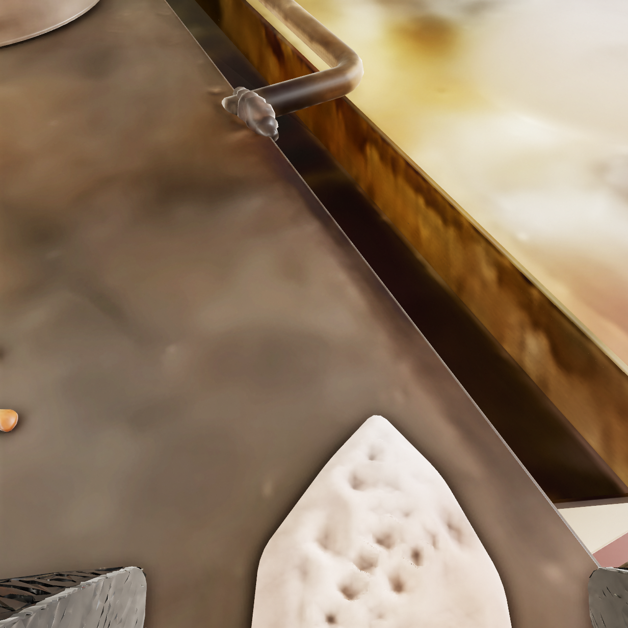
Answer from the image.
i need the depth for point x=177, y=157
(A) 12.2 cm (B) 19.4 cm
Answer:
(B)
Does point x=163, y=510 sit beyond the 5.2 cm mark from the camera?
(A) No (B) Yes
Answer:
(B)
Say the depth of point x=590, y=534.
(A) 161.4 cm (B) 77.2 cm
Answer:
(B)
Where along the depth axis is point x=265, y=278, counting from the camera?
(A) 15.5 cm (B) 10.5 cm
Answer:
(A)
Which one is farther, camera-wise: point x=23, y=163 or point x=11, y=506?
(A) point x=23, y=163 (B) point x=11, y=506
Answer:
(A)
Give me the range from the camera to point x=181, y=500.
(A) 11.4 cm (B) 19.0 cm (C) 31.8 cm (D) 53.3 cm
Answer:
(A)
